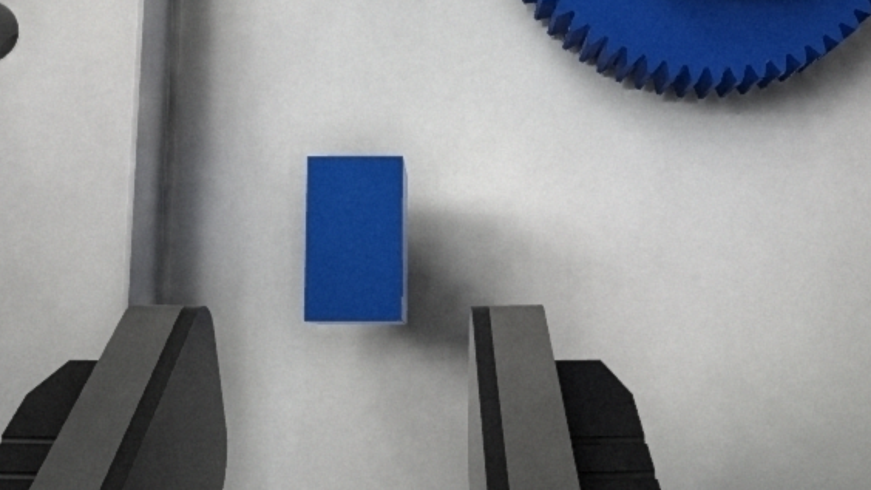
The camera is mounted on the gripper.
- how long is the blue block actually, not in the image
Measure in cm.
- 2.1cm
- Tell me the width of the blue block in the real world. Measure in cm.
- 1.3cm
